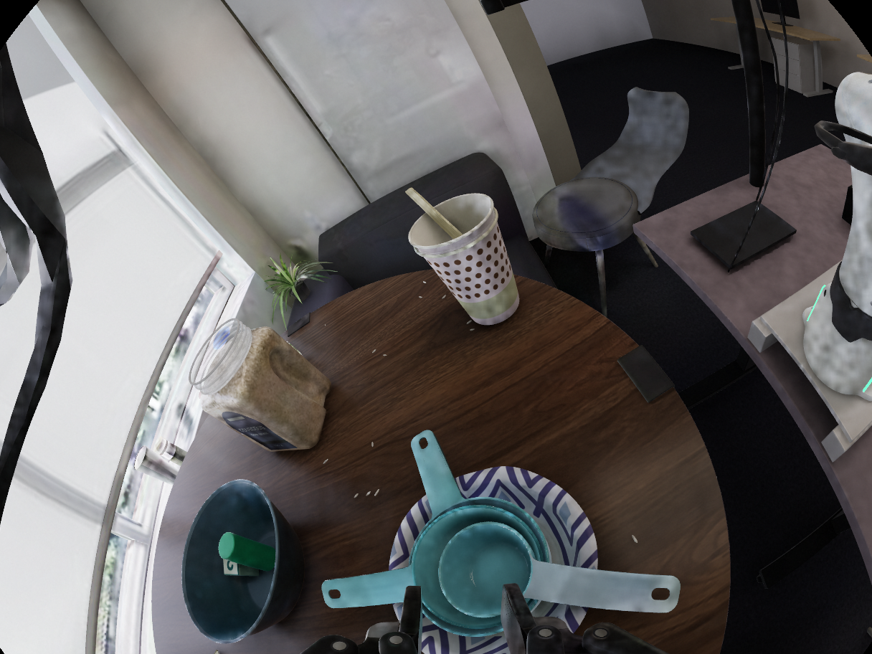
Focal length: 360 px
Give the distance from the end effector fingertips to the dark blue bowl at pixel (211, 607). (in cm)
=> About 32.4 cm.
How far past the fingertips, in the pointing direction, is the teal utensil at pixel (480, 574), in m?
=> 0.078 m along the approach axis.
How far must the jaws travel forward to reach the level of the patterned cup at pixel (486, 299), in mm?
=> About 196 mm along the axis.
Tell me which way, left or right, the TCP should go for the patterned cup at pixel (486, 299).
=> Right, judging by the image.
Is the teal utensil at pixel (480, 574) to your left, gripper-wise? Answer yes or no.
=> no
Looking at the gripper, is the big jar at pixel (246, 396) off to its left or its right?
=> Pretty sure it's left.
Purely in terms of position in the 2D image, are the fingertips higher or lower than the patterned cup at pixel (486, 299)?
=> In the 2D image, the fingertips appear lower than the patterned cup at pixel (486, 299).
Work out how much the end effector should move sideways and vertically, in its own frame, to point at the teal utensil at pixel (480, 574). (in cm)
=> The gripper should go 1.9 cm to the right and 2.7 cm down.
